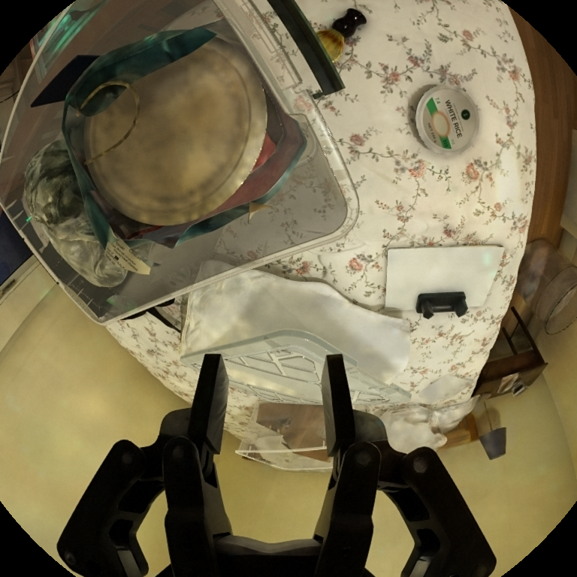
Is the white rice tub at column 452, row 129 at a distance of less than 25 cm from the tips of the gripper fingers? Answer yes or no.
no
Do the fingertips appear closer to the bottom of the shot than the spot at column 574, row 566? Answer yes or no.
no
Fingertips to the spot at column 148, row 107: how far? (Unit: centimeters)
approx. 32.9 cm
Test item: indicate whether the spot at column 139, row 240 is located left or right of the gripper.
left
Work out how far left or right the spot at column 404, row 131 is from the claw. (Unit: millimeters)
201 mm right
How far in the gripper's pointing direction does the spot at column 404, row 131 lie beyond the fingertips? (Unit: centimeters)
approx. 35.4 cm
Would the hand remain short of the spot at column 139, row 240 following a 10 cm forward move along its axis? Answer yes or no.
yes
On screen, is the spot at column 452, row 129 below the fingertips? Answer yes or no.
no
